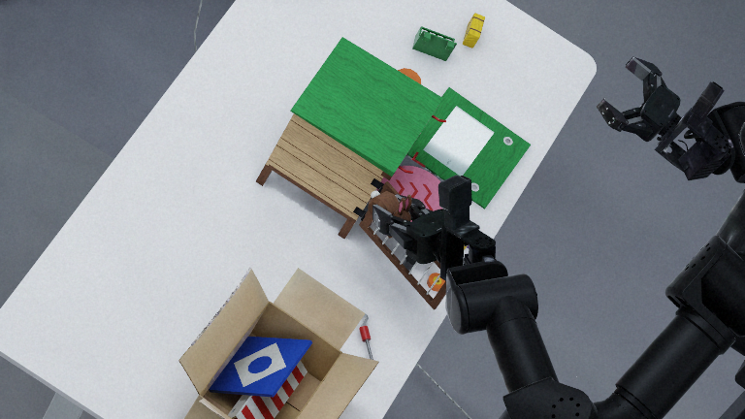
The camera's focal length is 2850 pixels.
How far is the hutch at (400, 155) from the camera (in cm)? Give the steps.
Physical size ~ 28.5 cm
Opposite edges: (342, 238), (442, 98)
Size in pixels = sqrt((442 - 342)**2 + (238 - 98)**2) = 172 px
Distance = focal length * physical size / size in pixels = 2850 * 28.5 / 172 = 472.2 cm
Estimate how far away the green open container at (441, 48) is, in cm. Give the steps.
Physical size ~ 7.2 cm
Opposite edges: (415, 37), (453, 51)
Size in pixels = sqrt((453 - 415)**2 + (51 - 37)**2) = 40 px
Distance = focal length * physical size / size in pixels = 2850 * 7.2 / 40 = 513.0 cm
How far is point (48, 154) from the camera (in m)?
5.565
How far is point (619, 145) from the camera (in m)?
6.079
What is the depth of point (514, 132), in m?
4.947
